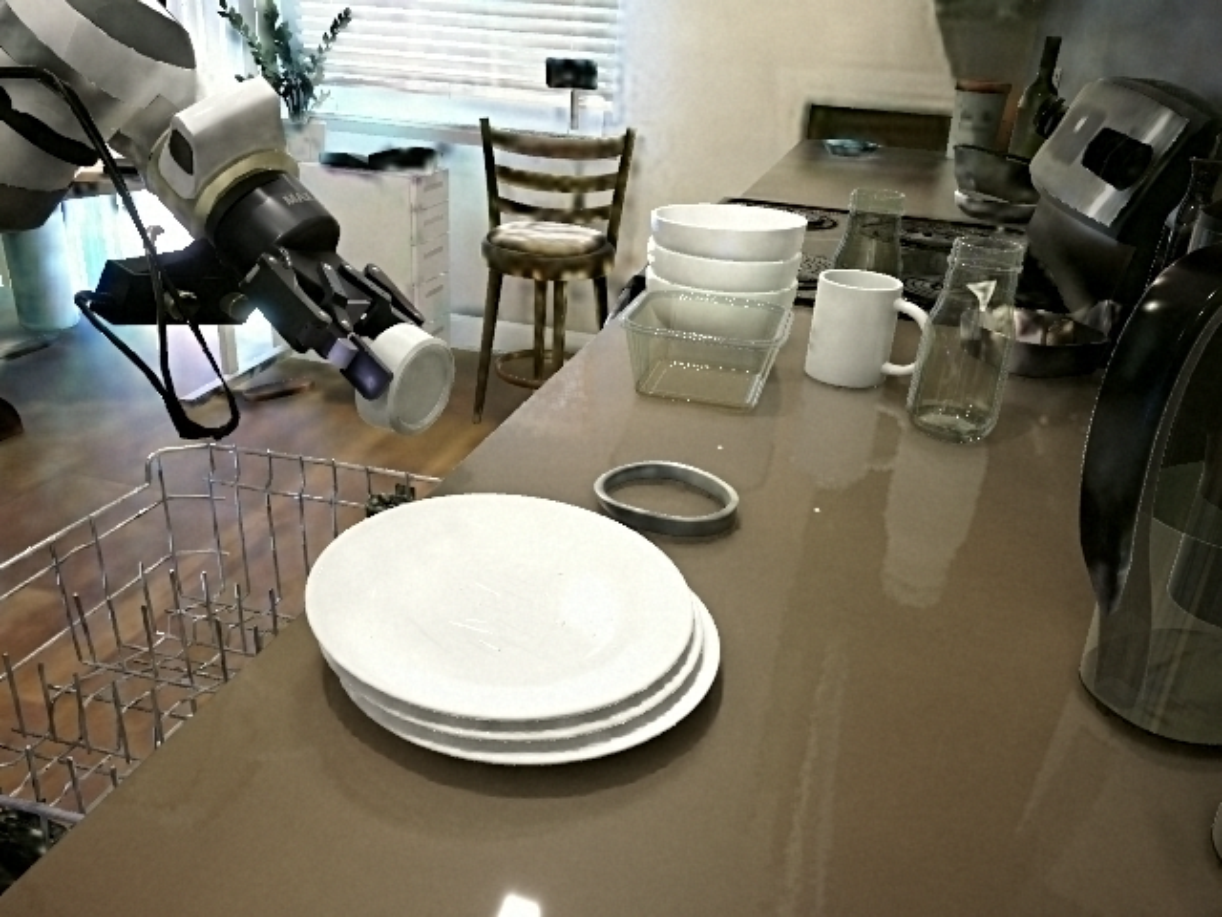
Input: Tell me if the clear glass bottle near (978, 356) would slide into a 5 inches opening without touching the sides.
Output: Yep
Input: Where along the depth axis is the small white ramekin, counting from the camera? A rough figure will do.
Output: Approximately 25 inches
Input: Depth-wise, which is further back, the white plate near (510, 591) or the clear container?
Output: The clear container
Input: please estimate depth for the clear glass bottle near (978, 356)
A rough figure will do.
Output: Approximately 31 inches
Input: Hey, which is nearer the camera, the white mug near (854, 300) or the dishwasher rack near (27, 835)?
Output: The dishwasher rack
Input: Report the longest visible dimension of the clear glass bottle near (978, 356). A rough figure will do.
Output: Approximately 7 inches
